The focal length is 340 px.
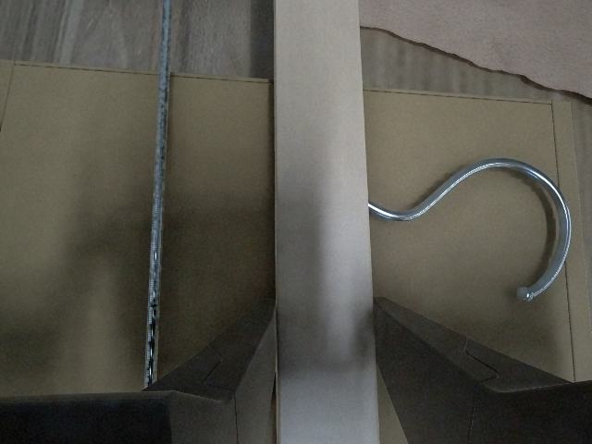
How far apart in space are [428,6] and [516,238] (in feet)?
0.509

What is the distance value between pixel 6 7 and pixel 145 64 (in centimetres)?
8.5

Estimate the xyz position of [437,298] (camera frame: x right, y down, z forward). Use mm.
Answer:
(47, 25, 115)

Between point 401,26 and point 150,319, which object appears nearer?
point 150,319

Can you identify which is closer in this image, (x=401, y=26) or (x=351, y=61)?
(x=351, y=61)

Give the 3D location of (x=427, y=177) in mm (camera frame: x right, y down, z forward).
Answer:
(47, -16, 122)

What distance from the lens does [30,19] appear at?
0.629 ft

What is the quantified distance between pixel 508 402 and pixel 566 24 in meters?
0.246

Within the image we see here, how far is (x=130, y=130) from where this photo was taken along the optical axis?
0.391ft

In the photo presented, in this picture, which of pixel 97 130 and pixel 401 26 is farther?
pixel 401 26

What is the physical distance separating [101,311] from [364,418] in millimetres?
86

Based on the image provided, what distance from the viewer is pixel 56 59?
0.189 m

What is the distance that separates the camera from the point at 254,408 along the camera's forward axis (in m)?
0.069

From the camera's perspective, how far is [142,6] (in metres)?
0.197

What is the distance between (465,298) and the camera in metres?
0.115

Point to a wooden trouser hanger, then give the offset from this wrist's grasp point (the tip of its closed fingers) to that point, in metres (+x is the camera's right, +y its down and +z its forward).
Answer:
(345,400), offset (0.007, 0.021, -0.011)

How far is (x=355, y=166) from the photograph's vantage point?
0.348 feet

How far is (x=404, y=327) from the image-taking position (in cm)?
7.9
